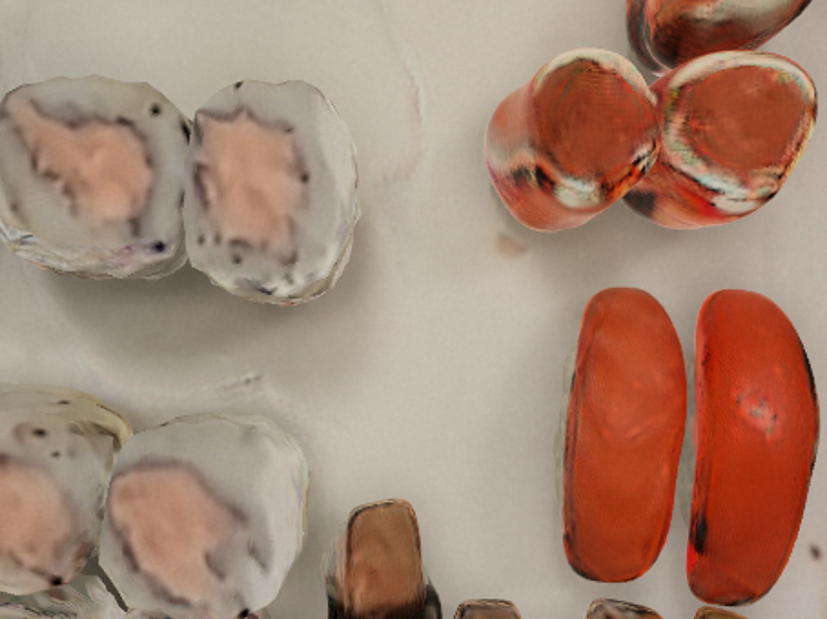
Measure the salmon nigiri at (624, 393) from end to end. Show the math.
True size ≈ 6.6 cm
Opposite edges: (600, 582), (638, 287)
Size in pixels = √((638 − 600)² + (582 − 287)²) = 297 px
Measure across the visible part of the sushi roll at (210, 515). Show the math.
True size ≈ 4.2 cm
Opposite edges: (105, 499), (307, 531)
Size in pixels = √((307 − 105)² + (531 − 499)²) = 205 px
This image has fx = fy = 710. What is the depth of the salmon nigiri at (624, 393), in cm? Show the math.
Distance = focal length × true size / size in pixels = 710 × 6.6 / 297 = 15.8 cm
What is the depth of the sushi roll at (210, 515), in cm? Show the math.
Distance = focal length × true size / size in pixels = 710 × 4.2 / 205 = 14.5 cm
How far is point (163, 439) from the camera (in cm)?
14.1
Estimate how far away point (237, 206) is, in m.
0.140
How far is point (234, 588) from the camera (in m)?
0.139
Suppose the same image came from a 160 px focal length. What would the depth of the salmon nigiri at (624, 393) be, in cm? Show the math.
Distance = focal length × true size / size in pixels = 160 × 6.6 / 297 = 3.6 cm
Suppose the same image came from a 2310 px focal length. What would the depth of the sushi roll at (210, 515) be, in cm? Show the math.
Distance = focal length × true size / size in pixels = 2310 × 4.2 / 205 = 47.3 cm
